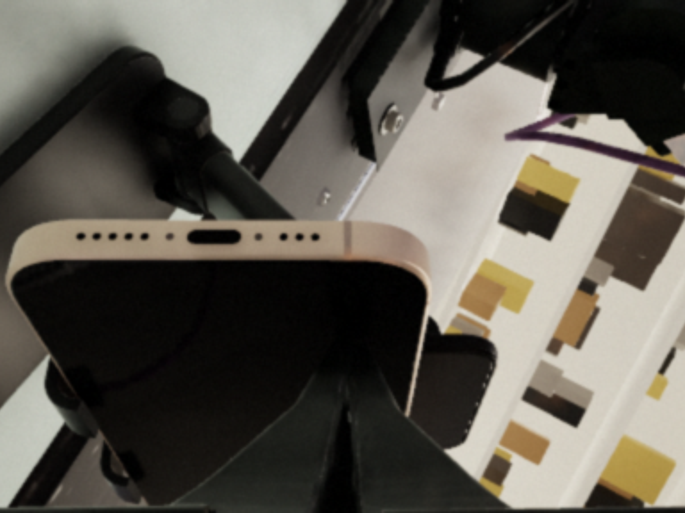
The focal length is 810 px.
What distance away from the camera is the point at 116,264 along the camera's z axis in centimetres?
12.8

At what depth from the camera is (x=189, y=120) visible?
22.3 cm

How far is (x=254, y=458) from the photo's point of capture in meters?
0.091

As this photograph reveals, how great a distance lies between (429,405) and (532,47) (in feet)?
0.773

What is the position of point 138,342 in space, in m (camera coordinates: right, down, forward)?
(-0.038, 0.016, 0.150)

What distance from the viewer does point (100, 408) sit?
0.577ft

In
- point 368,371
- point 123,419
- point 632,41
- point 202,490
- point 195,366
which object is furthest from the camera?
point 632,41

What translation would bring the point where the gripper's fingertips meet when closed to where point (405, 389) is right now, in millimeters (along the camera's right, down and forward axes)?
(12, 13, 24)

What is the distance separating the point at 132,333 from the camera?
14.7 cm

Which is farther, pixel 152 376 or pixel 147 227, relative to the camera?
pixel 152 376

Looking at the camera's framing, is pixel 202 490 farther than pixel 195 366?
No

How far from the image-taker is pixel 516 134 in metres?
0.487

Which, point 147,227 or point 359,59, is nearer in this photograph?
point 147,227

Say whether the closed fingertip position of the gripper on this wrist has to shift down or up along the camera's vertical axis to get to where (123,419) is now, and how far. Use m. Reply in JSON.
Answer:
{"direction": "down", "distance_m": 0.022}

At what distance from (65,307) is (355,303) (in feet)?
0.163

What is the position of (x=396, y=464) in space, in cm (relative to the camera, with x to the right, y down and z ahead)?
(0.6, 2.3, 8.9)

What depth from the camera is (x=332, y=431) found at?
100 millimetres

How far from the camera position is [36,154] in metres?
0.198

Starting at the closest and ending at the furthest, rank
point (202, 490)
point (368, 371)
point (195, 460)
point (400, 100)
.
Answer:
point (202, 490)
point (368, 371)
point (195, 460)
point (400, 100)

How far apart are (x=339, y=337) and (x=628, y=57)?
248mm

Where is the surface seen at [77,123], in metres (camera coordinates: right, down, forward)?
(-0.067, -0.034, 0.207)

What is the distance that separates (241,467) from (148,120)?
155 millimetres

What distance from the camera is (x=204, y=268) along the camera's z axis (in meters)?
0.129

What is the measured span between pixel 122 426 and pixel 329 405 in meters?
0.092

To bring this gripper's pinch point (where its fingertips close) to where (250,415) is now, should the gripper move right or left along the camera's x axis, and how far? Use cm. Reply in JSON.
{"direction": "left", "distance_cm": 2.1}

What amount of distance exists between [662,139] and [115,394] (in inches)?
11.74

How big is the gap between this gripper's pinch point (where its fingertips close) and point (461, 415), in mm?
72
